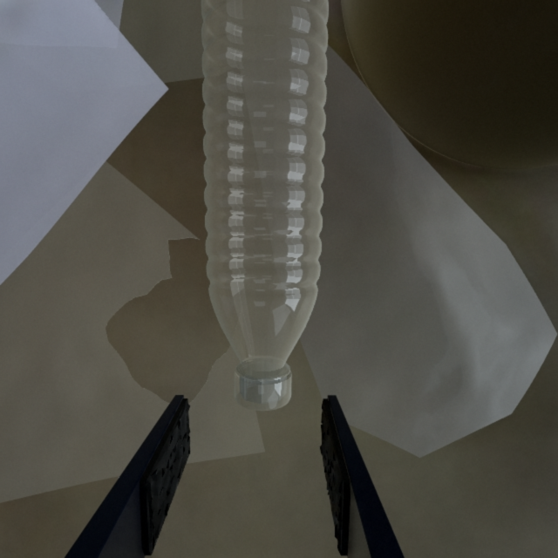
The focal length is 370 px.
Is the separation between the clear empty plastic bottle at (251, 224) and the camera under 30 cm?
yes
Compute the depth difference, the spot at pixel (170, 475) minus the spot at pixel (540, 82).
2.1 cm
Between the spot at pixel (108, 544) and the spot at pixel (342, 541), which is nearer the lens?
the spot at pixel (108, 544)
